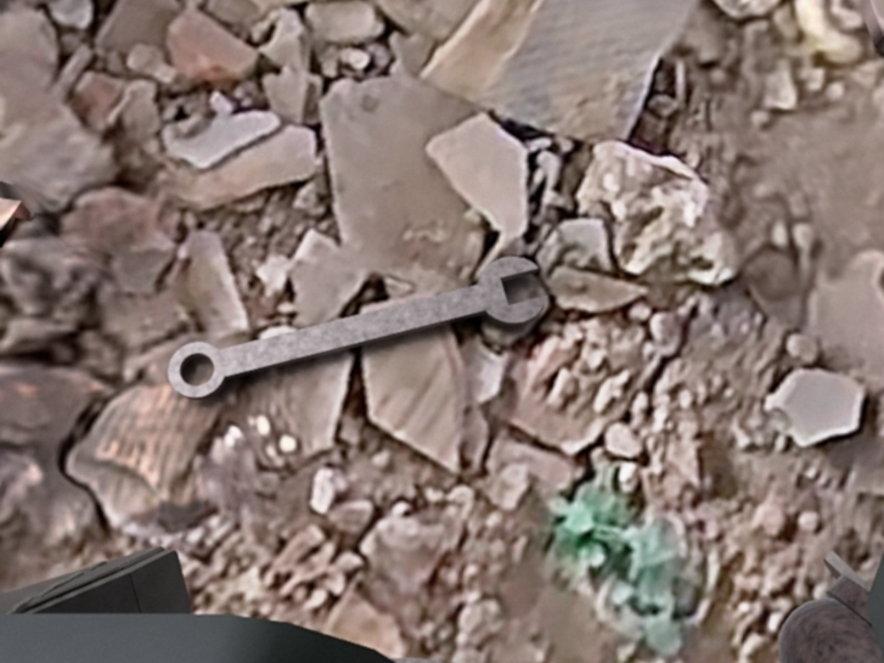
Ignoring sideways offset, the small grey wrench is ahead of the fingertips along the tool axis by 18.5 cm.
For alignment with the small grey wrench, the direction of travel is left.
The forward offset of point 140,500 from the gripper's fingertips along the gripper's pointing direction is 14.5 cm.
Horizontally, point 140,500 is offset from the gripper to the left.
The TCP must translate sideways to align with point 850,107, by 13.2 cm to the right.
